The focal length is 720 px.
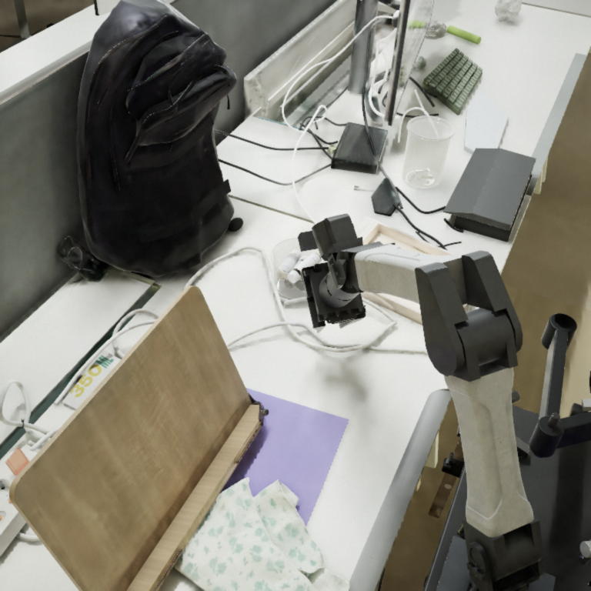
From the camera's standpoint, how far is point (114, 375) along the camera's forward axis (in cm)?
91.8

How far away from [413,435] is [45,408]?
2.184 feet

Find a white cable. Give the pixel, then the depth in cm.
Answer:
(312, 331), 133.0 cm

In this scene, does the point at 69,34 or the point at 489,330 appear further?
the point at 69,34

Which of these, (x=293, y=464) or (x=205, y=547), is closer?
(x=205, y=547)

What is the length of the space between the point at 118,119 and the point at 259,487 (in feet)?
2.144

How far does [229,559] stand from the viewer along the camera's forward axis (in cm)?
97.7

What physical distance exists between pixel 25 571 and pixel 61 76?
0.785m

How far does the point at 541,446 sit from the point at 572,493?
198 mm

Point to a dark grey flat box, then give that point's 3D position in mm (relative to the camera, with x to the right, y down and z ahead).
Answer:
[486,197], at (425, -218, 1608)

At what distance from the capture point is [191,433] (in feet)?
3.443

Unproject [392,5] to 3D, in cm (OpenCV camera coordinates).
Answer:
(25.2, -74.9, 186.9)

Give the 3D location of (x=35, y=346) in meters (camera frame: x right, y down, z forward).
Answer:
(-0.461, 0.091, 1.284)

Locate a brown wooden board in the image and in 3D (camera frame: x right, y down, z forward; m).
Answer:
(94, 502), at (-0.248, 0.255, 0.892)

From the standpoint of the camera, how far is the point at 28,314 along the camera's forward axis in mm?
1350

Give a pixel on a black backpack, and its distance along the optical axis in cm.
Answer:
(133, 149), 124.7 cm

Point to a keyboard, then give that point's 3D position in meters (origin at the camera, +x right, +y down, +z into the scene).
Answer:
(460, 85), at (0.474, -0.603, 2.077)

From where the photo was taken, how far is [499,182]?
65.15 inches

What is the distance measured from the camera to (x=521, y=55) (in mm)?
2317

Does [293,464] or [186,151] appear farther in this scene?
[186,151]

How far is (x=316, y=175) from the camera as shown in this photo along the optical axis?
1.741m

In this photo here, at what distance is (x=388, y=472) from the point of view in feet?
3.691
